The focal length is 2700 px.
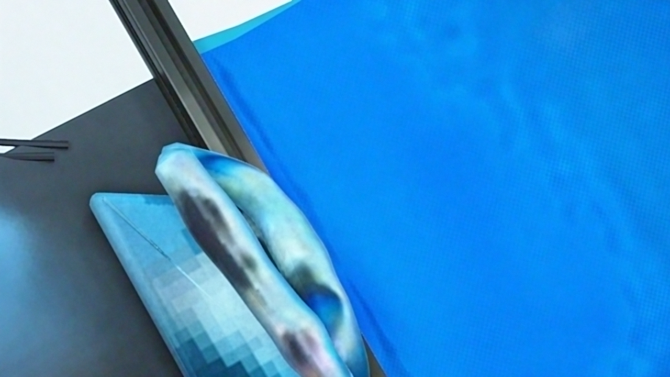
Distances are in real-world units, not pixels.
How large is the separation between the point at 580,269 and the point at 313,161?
0.136 metres

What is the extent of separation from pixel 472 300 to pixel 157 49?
18.6 cm

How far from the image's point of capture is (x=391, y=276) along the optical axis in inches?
49.17

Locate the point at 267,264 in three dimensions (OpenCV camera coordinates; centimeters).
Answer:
(-2.9, 3.3, 116.2)

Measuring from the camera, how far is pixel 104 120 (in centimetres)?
124.0

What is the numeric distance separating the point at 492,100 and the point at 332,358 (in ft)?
0.637

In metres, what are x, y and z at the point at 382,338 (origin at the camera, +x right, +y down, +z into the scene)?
(0.022, 0.068, 1.232)

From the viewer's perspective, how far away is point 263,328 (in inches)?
47.47

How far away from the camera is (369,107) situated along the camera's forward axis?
1271 mm

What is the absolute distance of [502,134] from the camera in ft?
4.208

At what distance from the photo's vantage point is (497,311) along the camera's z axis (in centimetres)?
125.6

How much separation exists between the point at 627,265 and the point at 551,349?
0.058 m

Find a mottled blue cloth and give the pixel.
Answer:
(289,309)

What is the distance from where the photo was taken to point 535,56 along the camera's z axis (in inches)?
51.11

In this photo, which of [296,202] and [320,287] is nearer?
[320,287]

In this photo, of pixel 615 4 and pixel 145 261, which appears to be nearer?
pixel 145 261

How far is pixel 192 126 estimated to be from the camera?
1.232m
